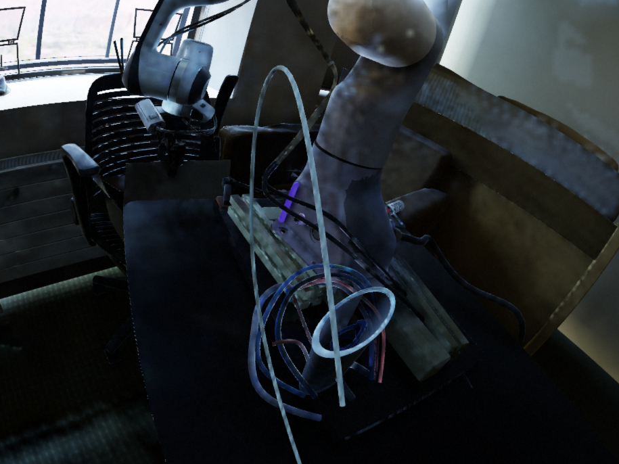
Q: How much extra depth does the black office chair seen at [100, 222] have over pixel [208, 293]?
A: 44.9cm
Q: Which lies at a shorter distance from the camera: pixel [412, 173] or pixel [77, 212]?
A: Pixel [77, 212]
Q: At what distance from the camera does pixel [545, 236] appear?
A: 115.4cm
